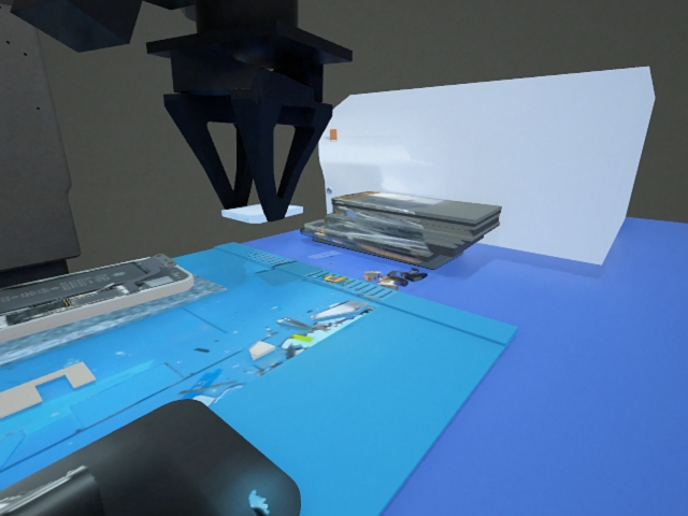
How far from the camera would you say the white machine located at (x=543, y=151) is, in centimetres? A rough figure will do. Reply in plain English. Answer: The camera is 30 cm from the white machine located at (x=543, y=151).
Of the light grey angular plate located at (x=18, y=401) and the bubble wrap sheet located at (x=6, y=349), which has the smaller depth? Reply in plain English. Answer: The light grey angular plate is closer to the camera.
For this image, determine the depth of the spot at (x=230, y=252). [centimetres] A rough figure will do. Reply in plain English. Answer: The camera is 34 cm from the spot at (x=230, y=252).
